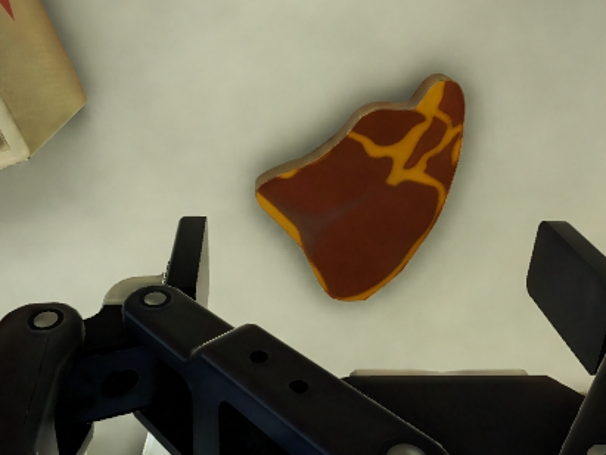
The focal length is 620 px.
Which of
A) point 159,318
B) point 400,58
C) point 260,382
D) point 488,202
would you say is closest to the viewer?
point 260,382

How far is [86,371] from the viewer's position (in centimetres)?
10.7

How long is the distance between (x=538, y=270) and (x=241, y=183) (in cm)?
11.4

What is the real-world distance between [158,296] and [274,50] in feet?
0.42

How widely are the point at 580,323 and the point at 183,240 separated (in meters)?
0.09

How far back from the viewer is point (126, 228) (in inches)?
9.41

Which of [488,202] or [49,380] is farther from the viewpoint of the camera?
[488,202]

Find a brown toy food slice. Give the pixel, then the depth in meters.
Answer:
[372,198], 0.229 meters

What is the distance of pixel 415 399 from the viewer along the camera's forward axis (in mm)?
96

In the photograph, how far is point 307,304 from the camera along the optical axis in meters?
0.26

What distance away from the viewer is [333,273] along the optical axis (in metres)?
0.24

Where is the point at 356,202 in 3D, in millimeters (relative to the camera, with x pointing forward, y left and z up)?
(230, -19, 9)

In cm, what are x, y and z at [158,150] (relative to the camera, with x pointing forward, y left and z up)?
(22.7, 5.4, 2.8)

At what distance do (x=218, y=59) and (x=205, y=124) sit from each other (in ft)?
0.08

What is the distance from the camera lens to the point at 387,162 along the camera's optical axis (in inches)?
8.82

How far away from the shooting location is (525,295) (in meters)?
0.27

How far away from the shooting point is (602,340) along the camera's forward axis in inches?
5.32

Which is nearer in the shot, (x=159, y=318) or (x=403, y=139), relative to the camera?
(x=159, y=318)
